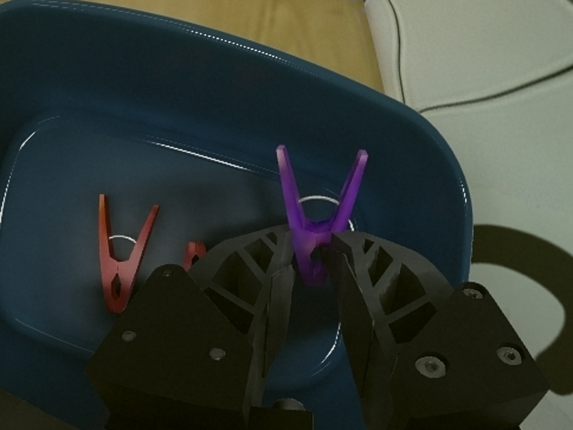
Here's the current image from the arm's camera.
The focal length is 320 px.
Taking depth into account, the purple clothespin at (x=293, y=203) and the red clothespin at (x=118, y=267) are 4 inches apart.
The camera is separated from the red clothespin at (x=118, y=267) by 5 inches.
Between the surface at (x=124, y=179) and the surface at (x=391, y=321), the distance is 5 inches.
